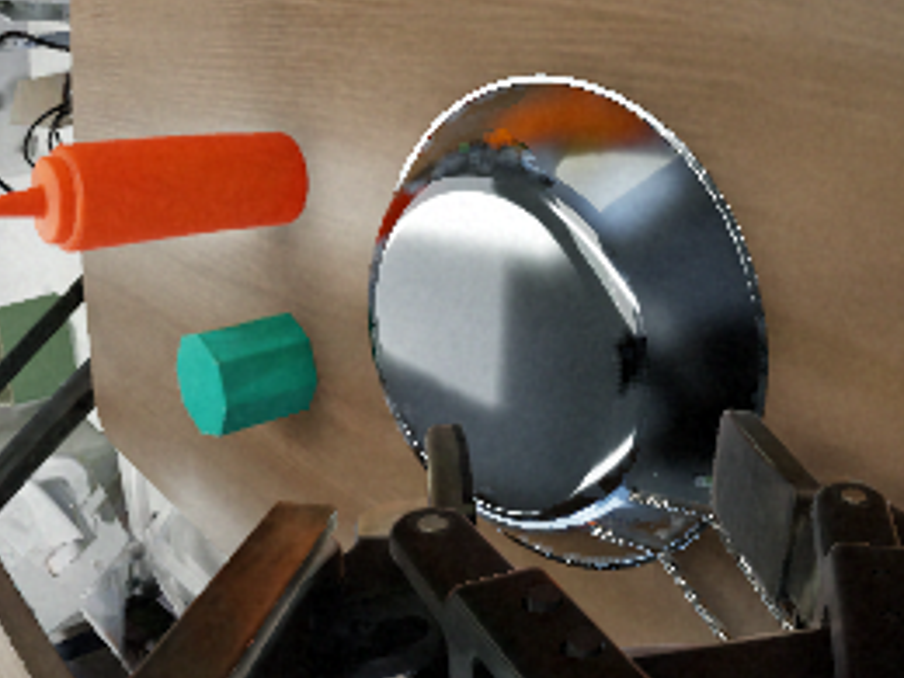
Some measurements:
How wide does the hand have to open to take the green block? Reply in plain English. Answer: The green block measures 2.1 in across.
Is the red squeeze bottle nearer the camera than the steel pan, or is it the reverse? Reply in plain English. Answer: Measured from the camera, the closer of the red squeeze bottle and the steel pan is the steel pan.
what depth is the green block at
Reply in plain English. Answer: Relative to the camera, the green block sits at a depth of 11.9 in.
